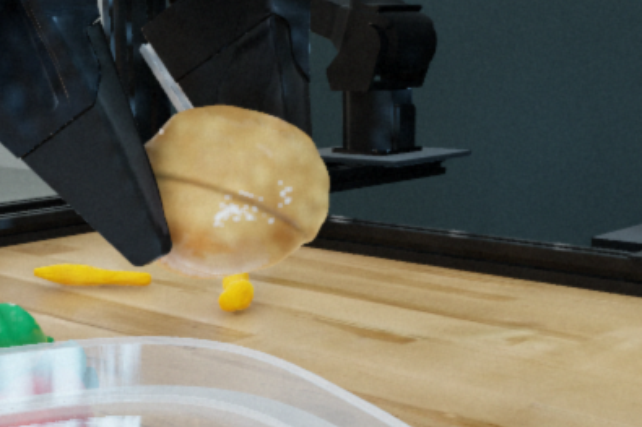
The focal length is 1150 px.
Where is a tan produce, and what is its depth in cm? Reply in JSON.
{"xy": [216, 181], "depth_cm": 23.7}
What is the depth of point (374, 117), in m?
1.09
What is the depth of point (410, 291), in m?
0.63
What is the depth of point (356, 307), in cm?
59.7
